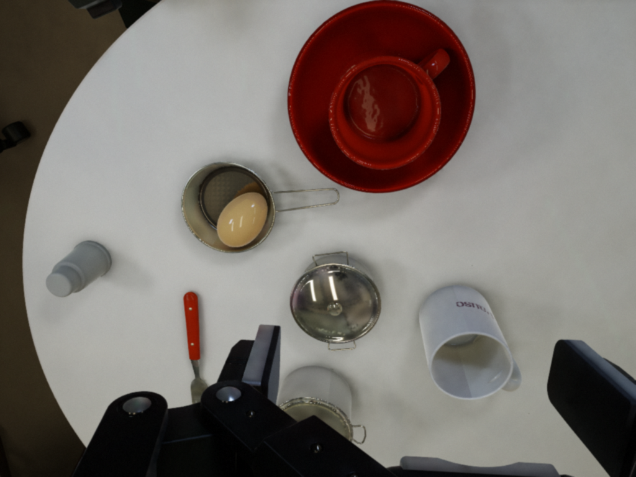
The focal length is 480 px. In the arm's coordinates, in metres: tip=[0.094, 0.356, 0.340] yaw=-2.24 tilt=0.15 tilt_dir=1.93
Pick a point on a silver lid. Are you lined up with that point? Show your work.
Silver lid: pixel (328, 294)
Where the gripper would land: (382, 160)
Gap right in the image: about -0.040 m
Gap up in the image: about -0.153 m
Image right, in the arm's axes = (cos(yaw), sin(yaw)) = (cos(-2.24), sin(-2.24)) = (-0.620, -0.784)
Image up, in the arm's axes = (-sin(yaw), cos(yaw)) = (0.784, -0.620)
Move = gap right * image right + gap up * image up = -0.040 * (-0.620, -0.784) + (-0.153) * (0.784, -0.620) = (-0.095, 0.126) m
New position = tip + move = (0.094, 0.356) + (-0.095, 0.126) = (-0.001, 0.482) m
Distance to move = sqrt((-0.095)^2 + 0.126^2) = 0.158 m
Lined up (within 0.02 m)? 0.158 >= 0.02, so no
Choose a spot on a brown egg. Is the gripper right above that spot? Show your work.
Brown egg: pixel (246, 212)
Where the gripper would land: (382, 160)
Gap right in the image: about -0.129 m
Gap up in the image: about -0.071 m
Image right, in the arm's axes = (cos(yaw), sin(yaw)) = (cos(-2.24), sin(-2.24)) = (-0.620, -0.784)
Image up, in the arm's axes = (-sin(yaw), cos(yaw)) = (0.784, -0.620)
Move = gap right * image right + gap up * image up = -0.129 * (-0.620, -0.784) + (-0.071) * (0.784, -0.620) = (0.024, 0.145) m
New position = tip + move = (0.094, 0.356) + (0.024, 0.145) = (0.118, 0.501) m
Distance to move = sqrt(0.024^2 + 0.145^2) = 0.147 m
Lined up (within 0.02 m)? 0.147 >= 0.02, so no
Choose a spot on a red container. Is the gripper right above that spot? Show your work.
Red container: pixel (364, 122)
Where the gripper would land: (382, 160)
Gap right in the image: about -0.019 m
Gap up in the image: about 0.021 m
Image right, in the arm's axes = (cos(yaw), sin(yaw)) = (cos(-2.24), sin(-2.24)) = (-0.620, -0.784)
Image up, in the arm's axes = (-sin(yaw), cos(yaw)) = (0.784, -0.620)
Move = gap right * image right + gap up * image up = -0.019 * (-0.620, -0.784) + 0.021 * (0.784, -0.620) = (0.028, 0.002) m
New position = tip + move = (0.094, 0.356) + (0.028, 0.002) = (0.122, 0.358) m
Distance to move = sqrt(0.028^2 + 0.002^2) = 0.028 m
Lined up (within 0.02 m)? 0.028 >= 0.02, so no
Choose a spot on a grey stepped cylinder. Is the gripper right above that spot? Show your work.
Grey stepped cylinder: pixel (63, 278)
Where the gripper would land: (382, 160)
Gap right in the image: about -0.315 m
Gap up in the image: about -0.152 m
Image right, in the arm's axes = (cos(yaw), sin(yaw)) = (cos(-2.24), sin(-2.24)) = (-0.620, -0.784)
Image up, in the arm's axes = (-sin(yaw), cos(yaw)) = (0.784, -0.620)
Move = gap right * image right + gap up * image up = -0.315 * (-0.620, -0.784) + (-0.152) * (0.784, -0.620) = (0.076, 0.341) m
New position = tip + move = (0.094, 0.356) + (0.076, 0.341) = (0.170, 0.697) m
Distance to move = sqrt(0.076^2 + 0.341^2) = 0.349 m
Lined up (within 0.02 m)? 0.349 >= 0.02, so no
